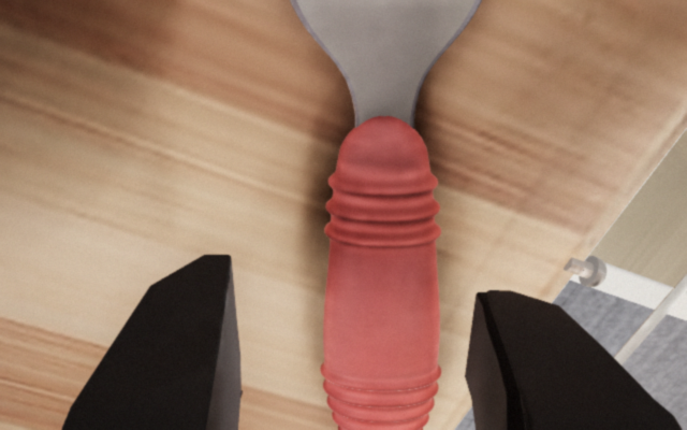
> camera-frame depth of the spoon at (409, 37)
It's roughly 11 centimeters from the lens.
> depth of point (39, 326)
It's roughly 14 centimeters from the lens.
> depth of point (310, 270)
It's roughly 13 centimeters from the lens.
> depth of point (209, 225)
It's roughly 13 centimeters from the lens.
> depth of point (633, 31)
It's roughly 11 centimeters from the lens.
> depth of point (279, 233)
It's roughly 13 centimeters from the lens.
